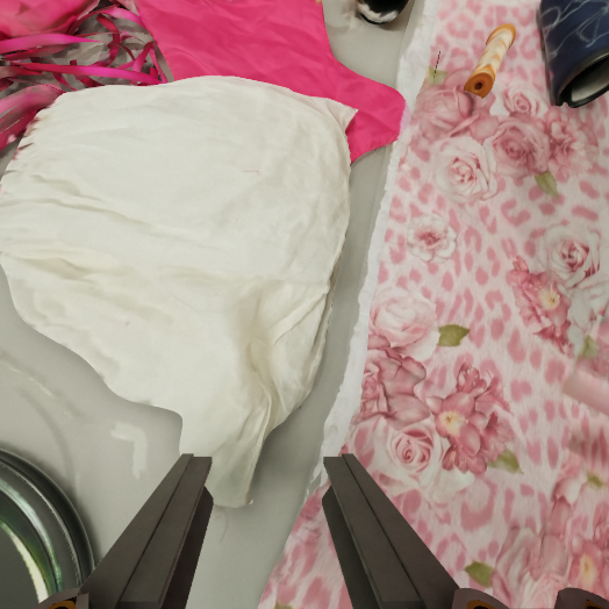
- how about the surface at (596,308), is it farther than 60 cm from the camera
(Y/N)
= N
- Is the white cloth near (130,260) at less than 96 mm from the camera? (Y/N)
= N
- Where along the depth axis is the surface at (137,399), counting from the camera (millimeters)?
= 127
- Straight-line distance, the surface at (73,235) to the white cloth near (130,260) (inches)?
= 1.4
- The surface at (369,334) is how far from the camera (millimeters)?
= 196
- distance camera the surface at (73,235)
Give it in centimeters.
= 14.4
